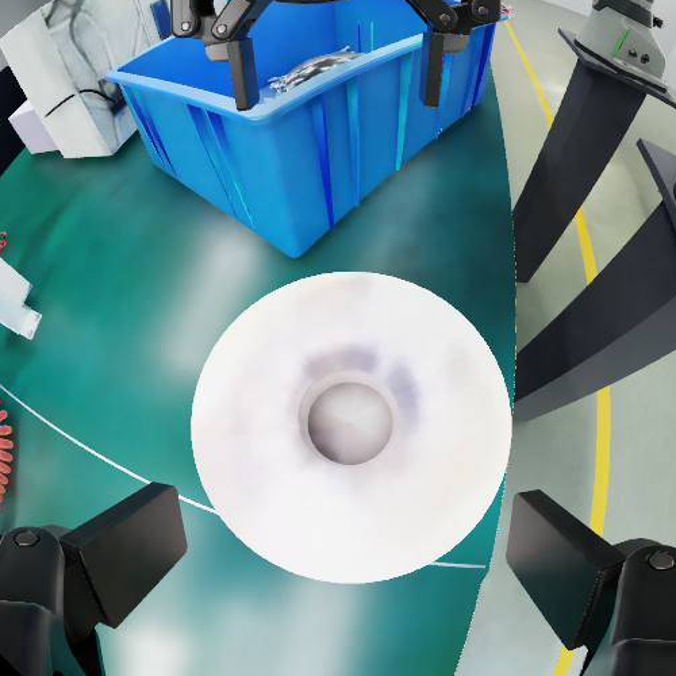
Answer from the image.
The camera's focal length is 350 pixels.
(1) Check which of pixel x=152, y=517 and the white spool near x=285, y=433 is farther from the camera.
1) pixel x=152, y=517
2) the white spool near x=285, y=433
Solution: 2
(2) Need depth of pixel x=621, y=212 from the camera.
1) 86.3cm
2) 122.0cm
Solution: 2
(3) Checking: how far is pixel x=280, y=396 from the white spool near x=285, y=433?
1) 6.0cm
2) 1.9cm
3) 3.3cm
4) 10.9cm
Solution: 2
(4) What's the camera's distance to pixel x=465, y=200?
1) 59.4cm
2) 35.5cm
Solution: 2
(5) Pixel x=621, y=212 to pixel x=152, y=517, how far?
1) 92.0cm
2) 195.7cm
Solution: 2
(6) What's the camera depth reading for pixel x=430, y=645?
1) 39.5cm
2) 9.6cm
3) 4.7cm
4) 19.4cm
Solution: 4
